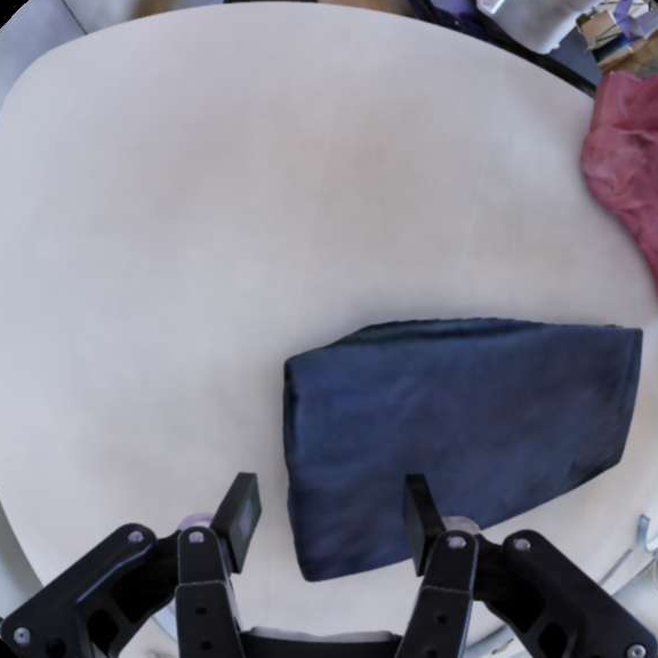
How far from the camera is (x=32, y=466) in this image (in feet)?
0.467

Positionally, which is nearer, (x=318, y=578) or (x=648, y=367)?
(x=318, y=578)

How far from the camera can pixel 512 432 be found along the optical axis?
5.56 inches

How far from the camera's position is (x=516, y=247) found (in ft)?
0.555

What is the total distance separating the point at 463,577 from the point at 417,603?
16mm

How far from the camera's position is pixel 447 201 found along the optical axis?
0.532 feet

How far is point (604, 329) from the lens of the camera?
0.145 metres

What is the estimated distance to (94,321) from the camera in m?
0.144

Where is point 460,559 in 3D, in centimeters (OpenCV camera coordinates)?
(3.3, 5.8, 6.0)

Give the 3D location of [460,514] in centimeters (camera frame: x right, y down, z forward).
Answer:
(7.0, 10.0, 13.9)

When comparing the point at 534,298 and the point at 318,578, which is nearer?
the point at 318,578

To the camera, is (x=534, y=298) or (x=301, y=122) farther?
(x=534, y=298)

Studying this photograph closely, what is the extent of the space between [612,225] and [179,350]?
13.18 inches

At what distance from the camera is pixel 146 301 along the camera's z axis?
148 mm

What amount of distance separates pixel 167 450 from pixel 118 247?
0.117m

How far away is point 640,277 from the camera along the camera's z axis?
0.620 feet

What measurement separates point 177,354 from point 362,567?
5.77 inches
